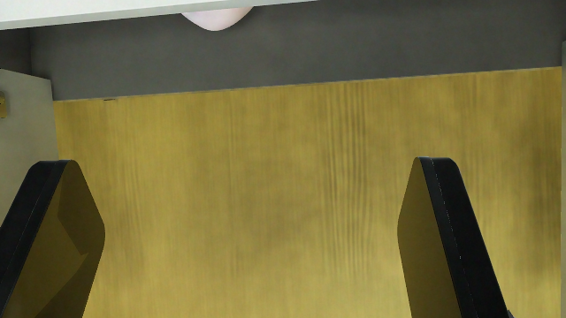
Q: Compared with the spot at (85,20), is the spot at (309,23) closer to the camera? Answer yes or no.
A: No.
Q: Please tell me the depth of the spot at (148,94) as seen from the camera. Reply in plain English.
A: From the viewpoint of this photo, the spot at (148,94) is 47.8 centimetres away.
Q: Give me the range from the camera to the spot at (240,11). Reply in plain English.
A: From the look of it, the spot at (240,11) is 38.9 centimetres from the camera.
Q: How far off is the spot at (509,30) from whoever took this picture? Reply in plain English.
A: The spot at (509,30) sits 42.6 centimetres from the camera.
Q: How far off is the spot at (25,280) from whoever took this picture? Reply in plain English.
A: The image puts the spot at (25,280) at a depth of 6.4 centimetres.
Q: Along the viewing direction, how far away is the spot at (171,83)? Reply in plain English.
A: The spot at (171,83) appears at a camera distance of 47.4 centimetres.
